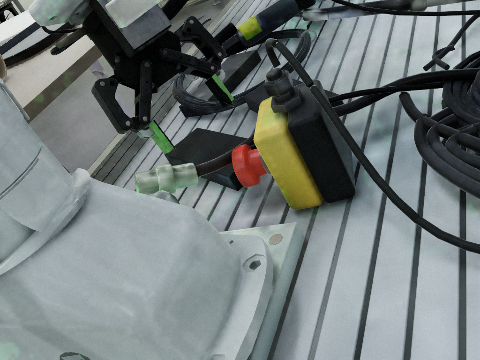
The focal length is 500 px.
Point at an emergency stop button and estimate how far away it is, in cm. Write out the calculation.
Position in the image: (315, 153)
Edge pixels: (255, 124), (353, 167)
Size in the image = sqrt((353 - 255)^2 + (167 - 124)^2) = 107 px
Actual size: about 9.4 cm
Distance = focal length * actual size / size in the image = 500 * 9.4 / 107 = 43.9 cm
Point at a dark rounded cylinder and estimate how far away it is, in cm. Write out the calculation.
Position in the image: (278, 10)
Edge pixels: (253, 15), (267, 35)
Size in the image = sqrt((267 - 253)^2 + (35 - 15)^2) = 24 px
Actual size: about 3.7 cm
Distance = focal length * actual size / size in the image = 500 * 3.7 / 24 = 77.1 cm
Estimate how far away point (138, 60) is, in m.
0.535
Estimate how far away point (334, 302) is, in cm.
34.7
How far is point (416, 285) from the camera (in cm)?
32.7
